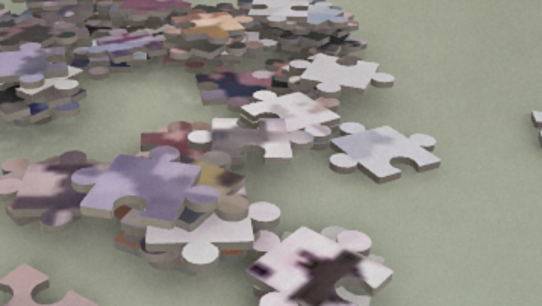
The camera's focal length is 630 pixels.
The spot at pixel (326, 93) closer than 290mm to the lens? Write 1 for yes and 0 for no.
=> 1
What is the range offset of the spot at pixel (351, 161) behind the spot at pixel (420, 273)?
=> 28mm
Let me know the depth of the spot at pixel (150, 93).
=> 177mm
Depth-wise, the spot at pixel (170, 135) or the spot at pixel (158, 247): which comes first?
=> The spot at pixel (158, 247)
Work out how far the spot at pixel (538, 290) is from the camera's viewpoint.
=> 116mm
What distance is there between the spot at pixel (420, 273) and the spot at pixel (170, 135)?
=> 63mm
